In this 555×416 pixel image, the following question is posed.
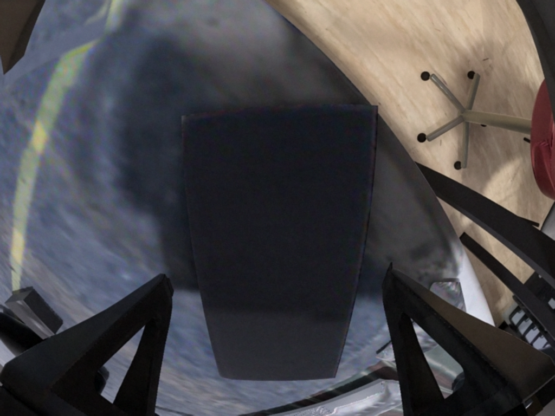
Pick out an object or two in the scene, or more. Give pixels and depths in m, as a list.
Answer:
- red stool (545, 161): 0.295 m
- small dark grey block (37, 319): 0.119 m
- dark tapered slab (285, 275): 0.093 m

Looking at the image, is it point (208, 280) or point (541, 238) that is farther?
point (541, 238)

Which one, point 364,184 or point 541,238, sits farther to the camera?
point 541,238

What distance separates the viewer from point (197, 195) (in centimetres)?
8.1

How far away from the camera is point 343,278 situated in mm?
94

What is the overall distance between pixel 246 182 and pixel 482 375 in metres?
0.09

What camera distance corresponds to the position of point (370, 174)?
7.7 centimetres

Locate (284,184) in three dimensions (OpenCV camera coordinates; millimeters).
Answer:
(2, -7, 79)

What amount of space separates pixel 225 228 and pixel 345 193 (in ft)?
0.14

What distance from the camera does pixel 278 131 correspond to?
0.238 ft

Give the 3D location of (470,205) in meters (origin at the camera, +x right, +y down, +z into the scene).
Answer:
(0.421, -0.006, 0.430)

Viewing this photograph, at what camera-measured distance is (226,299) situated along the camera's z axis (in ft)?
0.33

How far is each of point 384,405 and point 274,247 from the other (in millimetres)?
171

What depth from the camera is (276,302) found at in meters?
0.10

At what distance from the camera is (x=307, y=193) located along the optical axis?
80 millimetres

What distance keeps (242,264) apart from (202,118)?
0.176 ft

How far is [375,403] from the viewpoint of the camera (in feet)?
0.44

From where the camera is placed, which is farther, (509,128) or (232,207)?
(509,128)
